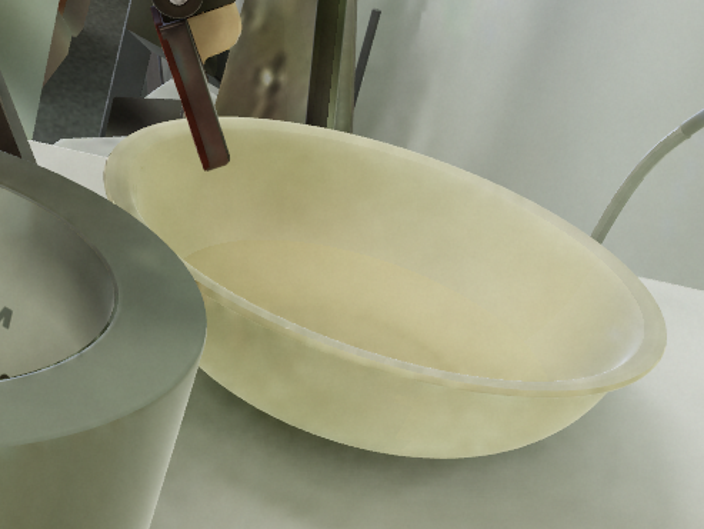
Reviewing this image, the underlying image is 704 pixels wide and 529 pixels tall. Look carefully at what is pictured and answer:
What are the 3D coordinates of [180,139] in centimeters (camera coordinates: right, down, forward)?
(-4.8, -3.5, 37.5)

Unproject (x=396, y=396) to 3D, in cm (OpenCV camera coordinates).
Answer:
(1.0, 3.0, 29.1)

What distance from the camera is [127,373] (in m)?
0.182

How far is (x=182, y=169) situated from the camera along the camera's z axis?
1.237 ft

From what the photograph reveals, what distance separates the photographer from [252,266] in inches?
15.47

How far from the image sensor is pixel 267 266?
39.7 cm

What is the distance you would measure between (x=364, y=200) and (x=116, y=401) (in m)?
0.248

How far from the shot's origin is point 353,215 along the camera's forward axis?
1.365ft

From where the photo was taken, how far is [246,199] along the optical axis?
1.311 ft

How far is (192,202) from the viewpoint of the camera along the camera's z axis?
1.254 ft

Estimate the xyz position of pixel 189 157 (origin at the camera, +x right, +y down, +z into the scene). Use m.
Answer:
(-0.047, -0.030, 0.379)

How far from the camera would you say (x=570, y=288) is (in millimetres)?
390

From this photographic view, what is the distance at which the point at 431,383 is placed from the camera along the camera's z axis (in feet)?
0.925
